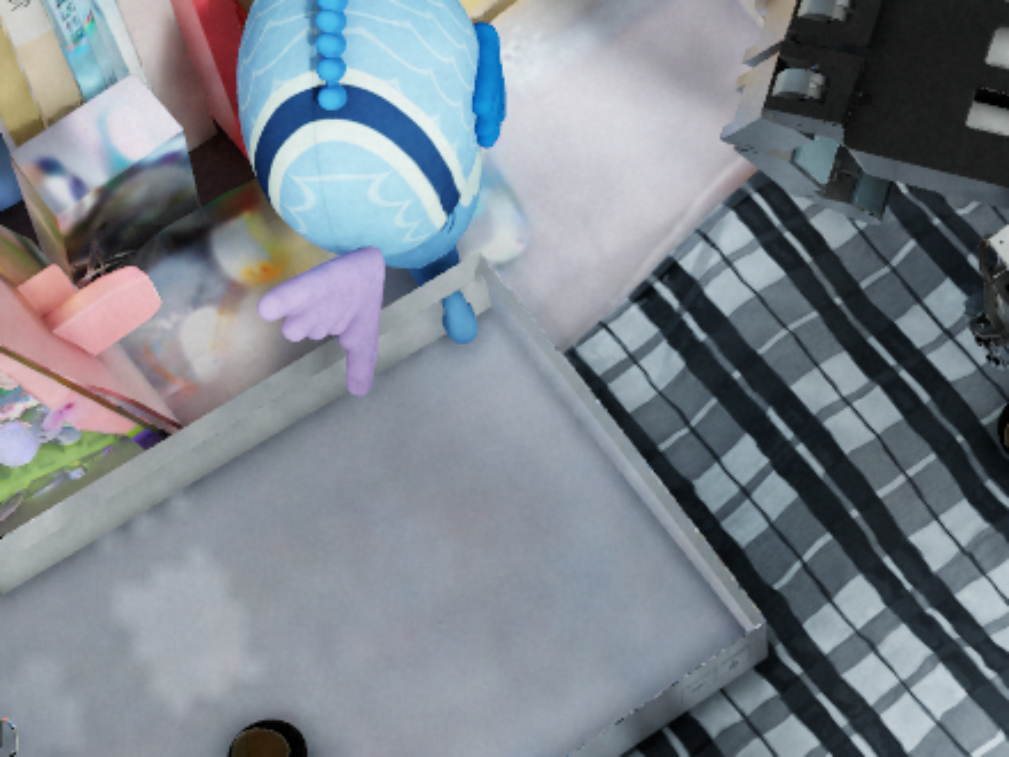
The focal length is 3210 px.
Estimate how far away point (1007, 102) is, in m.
1.18
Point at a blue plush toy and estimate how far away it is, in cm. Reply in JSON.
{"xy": [358, 88], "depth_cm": 130.1}
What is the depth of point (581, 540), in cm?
137.4
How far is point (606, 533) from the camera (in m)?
1.38
